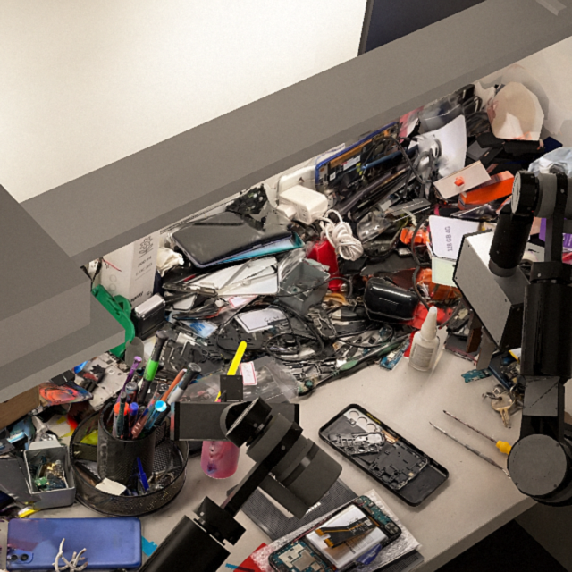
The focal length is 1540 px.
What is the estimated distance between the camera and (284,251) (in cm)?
222.7

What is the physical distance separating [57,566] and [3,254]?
0.718 meters

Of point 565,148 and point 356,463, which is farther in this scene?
point 565,148

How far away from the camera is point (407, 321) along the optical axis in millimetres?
2160

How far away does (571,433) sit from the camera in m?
1.922

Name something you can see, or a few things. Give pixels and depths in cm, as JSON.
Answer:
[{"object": "black phone back cover", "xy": [349, 420], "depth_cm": 205.5}, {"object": "black phone housing", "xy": [397, 476], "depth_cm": 199.1}, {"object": "opened phone", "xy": [335, 535], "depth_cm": 189.3}, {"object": "grey parts bin", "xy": [59, 452], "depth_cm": 193.0}]

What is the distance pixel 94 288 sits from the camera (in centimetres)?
210.8

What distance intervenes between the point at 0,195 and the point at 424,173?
3.900 feet

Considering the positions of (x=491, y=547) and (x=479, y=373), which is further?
(x=491, y=547)

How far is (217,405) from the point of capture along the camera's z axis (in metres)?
1.729

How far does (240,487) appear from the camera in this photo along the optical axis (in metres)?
1.577

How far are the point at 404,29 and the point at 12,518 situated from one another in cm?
91.2

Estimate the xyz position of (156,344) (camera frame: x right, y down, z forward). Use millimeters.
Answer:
(-154, 70, 1836)

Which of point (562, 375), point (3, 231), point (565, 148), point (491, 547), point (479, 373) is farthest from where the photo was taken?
point (491, 547)

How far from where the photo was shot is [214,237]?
2.185 metres

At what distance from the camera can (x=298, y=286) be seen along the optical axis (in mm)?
2209

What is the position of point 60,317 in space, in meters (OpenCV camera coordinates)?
(-0.173, 0.024, 1.181)

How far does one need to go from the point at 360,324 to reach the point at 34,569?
60.4 centimetres
